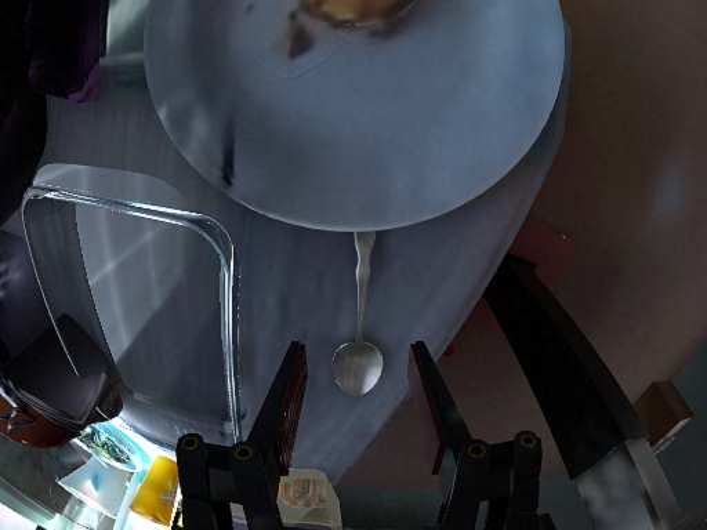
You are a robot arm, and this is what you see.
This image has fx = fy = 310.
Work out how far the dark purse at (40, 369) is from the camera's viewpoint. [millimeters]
176
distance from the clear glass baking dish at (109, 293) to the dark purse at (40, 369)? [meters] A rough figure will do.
0.12
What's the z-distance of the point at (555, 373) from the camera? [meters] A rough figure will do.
0.60
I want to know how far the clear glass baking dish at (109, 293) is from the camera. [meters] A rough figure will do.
0.21
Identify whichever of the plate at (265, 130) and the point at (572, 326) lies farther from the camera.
point at (572, 326)
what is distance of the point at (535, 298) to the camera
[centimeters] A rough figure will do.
77
